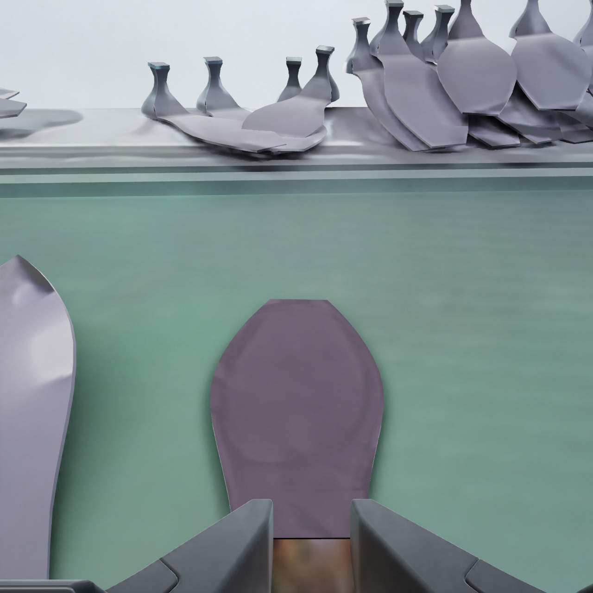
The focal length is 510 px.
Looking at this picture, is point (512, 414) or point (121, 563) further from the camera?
point (512, 414)

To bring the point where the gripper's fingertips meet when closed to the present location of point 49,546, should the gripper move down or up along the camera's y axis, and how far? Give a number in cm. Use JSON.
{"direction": "down", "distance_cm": 3.7}

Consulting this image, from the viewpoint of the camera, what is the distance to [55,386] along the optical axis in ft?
0.665

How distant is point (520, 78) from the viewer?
1.712 ft

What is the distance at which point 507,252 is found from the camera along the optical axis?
355mm

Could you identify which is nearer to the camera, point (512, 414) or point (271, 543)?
point (271, 543)

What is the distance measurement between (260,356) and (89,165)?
0.291m

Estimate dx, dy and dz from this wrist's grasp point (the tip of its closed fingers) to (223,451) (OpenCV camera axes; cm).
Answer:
(-3.1, 1.7, 10.3)

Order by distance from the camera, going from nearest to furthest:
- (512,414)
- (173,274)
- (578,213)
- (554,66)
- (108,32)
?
(512,414) → (173,274) → (578,213) → (554,66) → (108,32)

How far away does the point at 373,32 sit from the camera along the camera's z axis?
131.4 centimetres

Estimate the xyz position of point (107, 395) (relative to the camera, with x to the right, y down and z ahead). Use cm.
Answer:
(-8.7, 4.6, 23.4)

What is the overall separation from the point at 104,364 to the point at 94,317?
0.044m

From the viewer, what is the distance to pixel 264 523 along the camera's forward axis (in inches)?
3.17

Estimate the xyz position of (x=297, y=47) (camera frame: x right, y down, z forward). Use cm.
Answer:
(0.3, -64.7, 132.1)

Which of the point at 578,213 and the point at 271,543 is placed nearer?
the point at 271,543

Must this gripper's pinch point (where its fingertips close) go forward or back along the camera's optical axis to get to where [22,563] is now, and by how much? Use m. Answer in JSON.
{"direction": "forward", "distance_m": 0.064}

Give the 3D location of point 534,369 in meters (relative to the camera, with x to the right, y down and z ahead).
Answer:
(0.118, 0.036, 0.252)

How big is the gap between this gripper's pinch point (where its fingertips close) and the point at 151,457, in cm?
12.5

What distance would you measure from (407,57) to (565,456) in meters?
0.501

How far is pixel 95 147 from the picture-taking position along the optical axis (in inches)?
19.13

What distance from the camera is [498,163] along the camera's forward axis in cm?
46.1

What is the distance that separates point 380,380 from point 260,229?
0.182m

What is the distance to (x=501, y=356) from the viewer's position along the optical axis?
0.260 meters

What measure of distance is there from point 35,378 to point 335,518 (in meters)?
0.131

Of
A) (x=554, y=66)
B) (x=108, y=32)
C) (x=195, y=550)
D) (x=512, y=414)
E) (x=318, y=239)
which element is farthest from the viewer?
(x=108, y=32)

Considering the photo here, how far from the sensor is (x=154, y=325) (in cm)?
28.0

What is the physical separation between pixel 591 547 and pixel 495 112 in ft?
1.355
